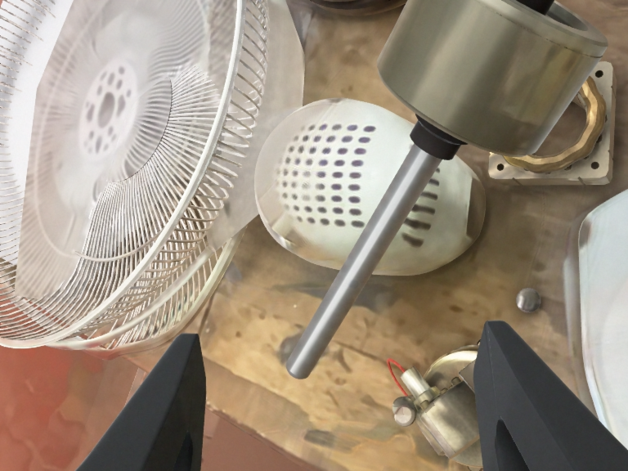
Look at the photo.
Compute the distance between the fingertips and the metallic rotor. In m, please. -> About 0.066 m from the metallic rotor.
How far should the end effector advance along its axis to be level with the small round metal hardware? In m, please. -> About 0.237 m along the axis.
Is the motor stator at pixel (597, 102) on the gripper's right or left side? -> From what I can see, right.
From the tips of the fingers, how far forward along the approach axis is the spot at pixel (225, 138)? In m, please. -> 0.364 m forward.
Estimate how far the small round metal hardware sits to the left or right of the gripper tips. In m, please. -> 0.135 m to the right.
What depth would a depth sensor at the camera report for the motor stator? In m, please. -> I'd say 0.396 m.
